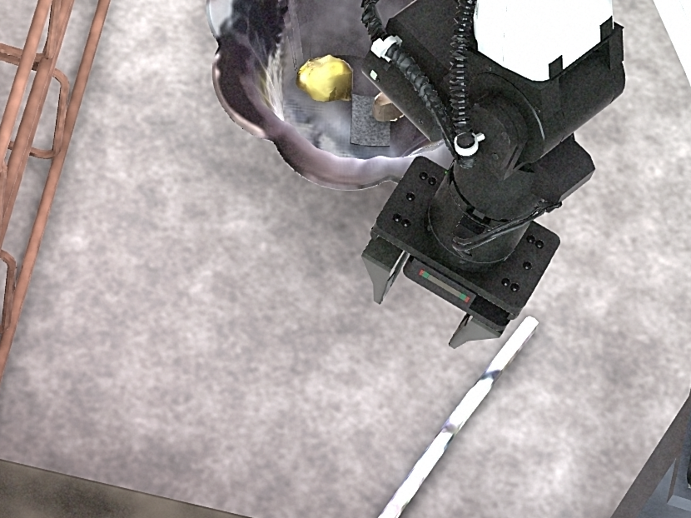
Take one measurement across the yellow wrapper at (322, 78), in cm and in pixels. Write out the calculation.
Real size ≈ 4.1 cm
Opposite edges: (296, 78), (352, 78)
Size in pixels = 352 − 296 = 56 px
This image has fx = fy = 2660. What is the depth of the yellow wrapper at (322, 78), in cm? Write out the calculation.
Distance from the camera = focal length × real size ÷ size in pixels = 2660 × 4.1 ÷ 56 = 194.7 cm
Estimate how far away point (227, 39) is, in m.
1.776
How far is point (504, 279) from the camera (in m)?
1.575
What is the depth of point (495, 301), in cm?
157.2
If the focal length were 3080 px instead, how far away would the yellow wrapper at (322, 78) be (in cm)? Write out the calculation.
Distance from the camera = focal length × real size ÷ size in pixels = 3080 × 4.1 ÷ 56 = 225.5 cm
